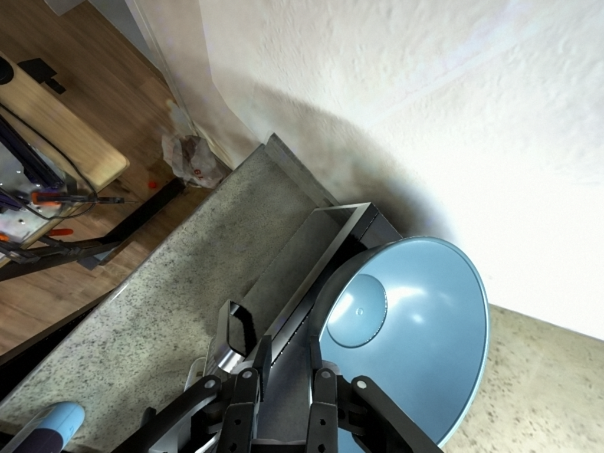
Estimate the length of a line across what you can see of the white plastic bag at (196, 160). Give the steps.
True size ~ 30.9 cm
Edge pixels: (172, 153), (223, 168)
Size in the image = sqrt((223 - 172)**2 + (168 - 153)**2) = 53 px
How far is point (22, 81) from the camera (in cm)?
40.7
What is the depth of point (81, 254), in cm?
80.4
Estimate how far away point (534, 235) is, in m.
0.228
